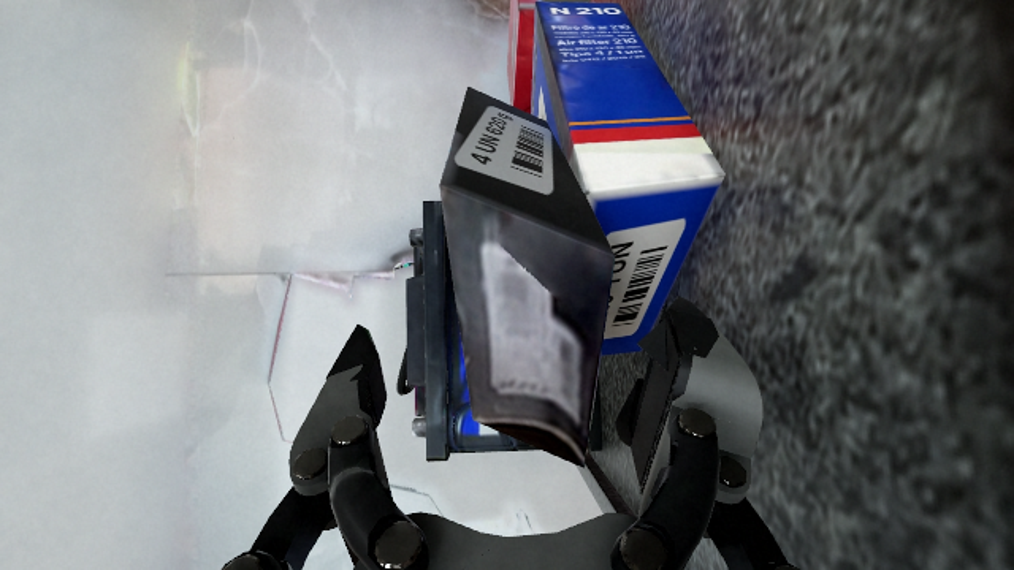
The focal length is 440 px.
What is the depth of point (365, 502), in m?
0.081
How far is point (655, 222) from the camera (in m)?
0.178
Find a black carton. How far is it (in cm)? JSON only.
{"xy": [542, 330], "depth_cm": 14.6}
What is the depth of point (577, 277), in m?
0.128
